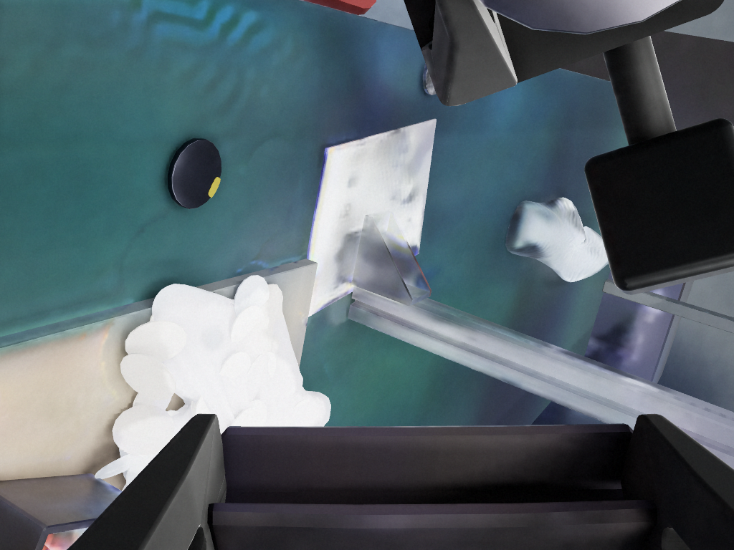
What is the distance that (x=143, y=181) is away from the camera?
49.4 centimetres

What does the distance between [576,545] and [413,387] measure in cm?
101.0

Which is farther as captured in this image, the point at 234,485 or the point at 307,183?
the point at 307,183

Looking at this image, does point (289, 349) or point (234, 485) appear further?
point (289, 349)

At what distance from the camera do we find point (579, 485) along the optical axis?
0.110m

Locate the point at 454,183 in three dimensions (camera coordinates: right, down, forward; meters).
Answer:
(0.117, -0.122, 0.983)

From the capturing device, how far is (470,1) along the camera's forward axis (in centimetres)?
13.1

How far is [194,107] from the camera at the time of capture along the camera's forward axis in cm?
51.4

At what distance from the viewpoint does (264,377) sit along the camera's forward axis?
0.623 meters

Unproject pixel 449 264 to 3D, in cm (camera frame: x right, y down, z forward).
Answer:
(12.0, -1.5, 106.7)

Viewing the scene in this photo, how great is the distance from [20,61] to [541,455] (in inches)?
14.95

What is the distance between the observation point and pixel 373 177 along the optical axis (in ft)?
2.536

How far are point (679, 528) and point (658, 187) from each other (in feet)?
0.462

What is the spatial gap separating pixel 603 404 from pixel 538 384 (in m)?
0.064

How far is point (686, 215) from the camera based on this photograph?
206 millimetres

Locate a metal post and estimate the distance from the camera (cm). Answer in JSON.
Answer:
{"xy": [508, 353], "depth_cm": 73.7}

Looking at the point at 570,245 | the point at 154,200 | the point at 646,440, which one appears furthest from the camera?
the point at 570,245

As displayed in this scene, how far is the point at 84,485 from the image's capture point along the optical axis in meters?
0.489
